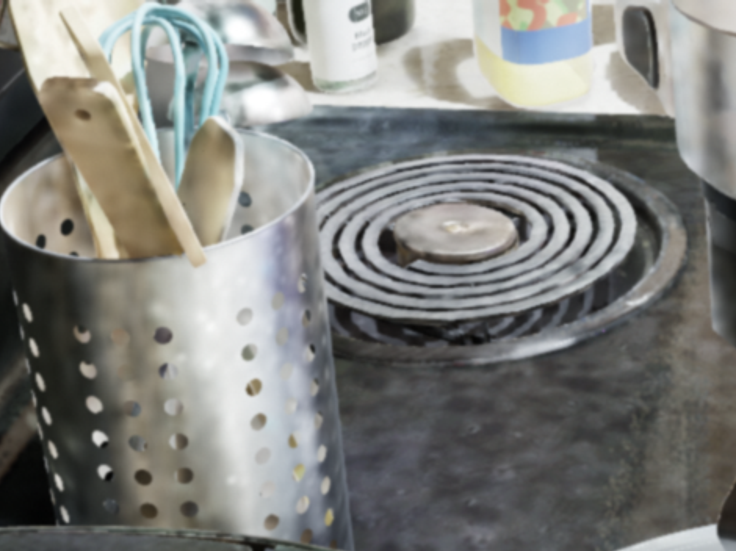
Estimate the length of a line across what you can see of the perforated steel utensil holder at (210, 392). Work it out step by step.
Actual size ≈ 11.4 cm
Edge pixels: (28, 369), (330, 337)
Size in pixels = √((330 − 28)² + (369 − 337)²) = 304 px
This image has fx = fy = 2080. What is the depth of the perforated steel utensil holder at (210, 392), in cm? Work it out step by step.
Distance = focal length × actual size ÷ size in pixels = 2080 × 11.4 ÷ 304 = 78.0 cm
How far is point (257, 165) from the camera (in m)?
0.83
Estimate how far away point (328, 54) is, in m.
1.41
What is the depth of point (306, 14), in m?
1.41
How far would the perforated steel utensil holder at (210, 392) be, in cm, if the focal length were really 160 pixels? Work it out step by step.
Distance = focal length × actual size ÷ size in pixels = 160 × 11.4 ÷ 304 = 6.0 cm
